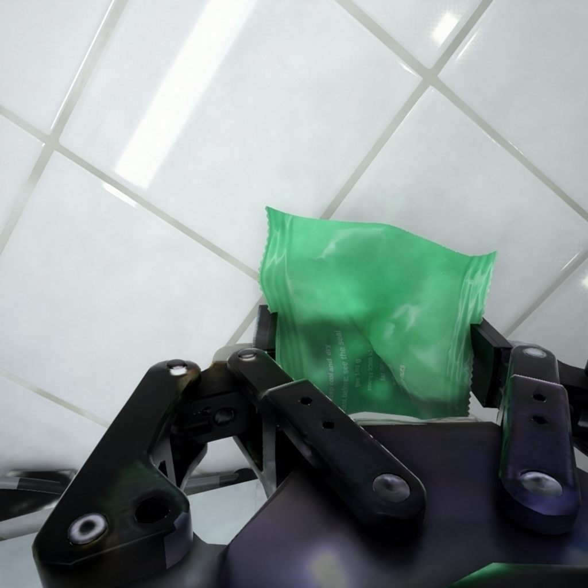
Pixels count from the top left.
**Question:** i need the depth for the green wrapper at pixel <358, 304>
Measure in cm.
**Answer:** Roughly 14.8 cm.

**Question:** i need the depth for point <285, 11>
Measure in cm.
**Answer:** Roughly 16.5 cm.

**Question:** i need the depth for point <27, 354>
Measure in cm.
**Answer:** Roughly 21.7 cm.

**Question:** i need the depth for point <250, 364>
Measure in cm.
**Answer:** Roughly 11.5 cm.

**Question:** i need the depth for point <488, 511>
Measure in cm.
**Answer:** Roughly 7.5 cm.

